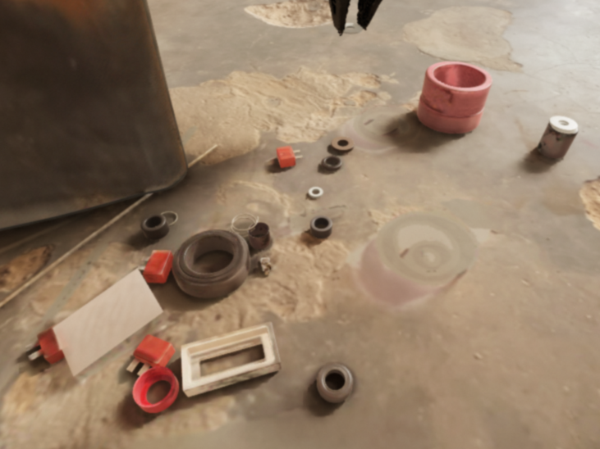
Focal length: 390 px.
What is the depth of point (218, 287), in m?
0.27
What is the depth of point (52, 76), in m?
0.25
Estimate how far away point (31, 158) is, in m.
0.28
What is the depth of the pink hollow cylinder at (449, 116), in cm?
41.4
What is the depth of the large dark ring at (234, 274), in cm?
27.3
